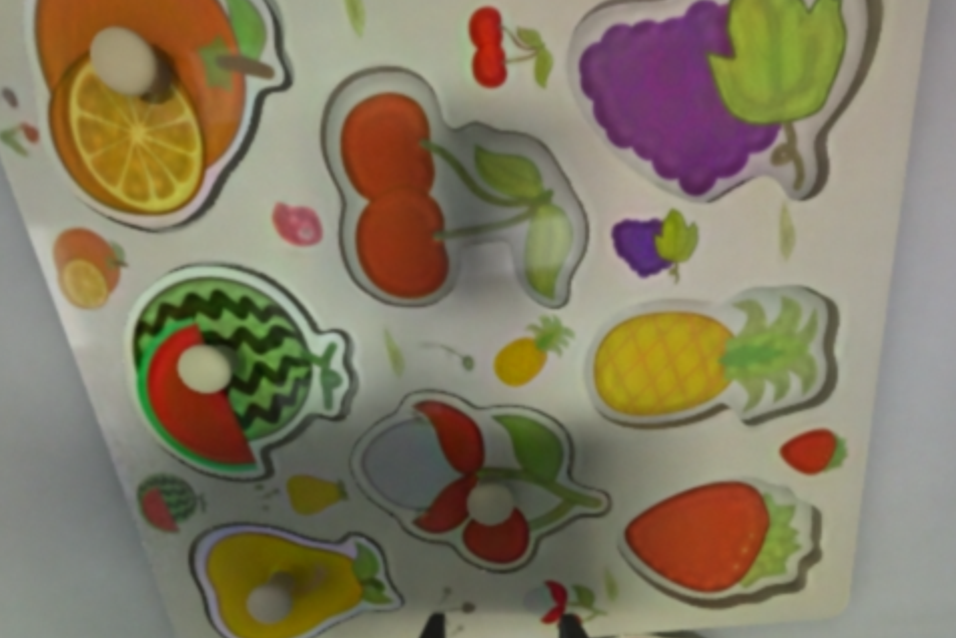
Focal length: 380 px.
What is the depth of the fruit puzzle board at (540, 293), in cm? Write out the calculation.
Actual span ≈ 22.3 cm
Opposite edges: (50, 293), (887, 293)
Span in the image = 887 − 50 = 837 px
Distance from the camera = focal length × actual span ÷ span in the image = 380 × 22.3 ÷ 837 = 10.1 cm
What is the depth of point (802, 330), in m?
0.11
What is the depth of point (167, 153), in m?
0.09
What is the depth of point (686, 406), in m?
0.11
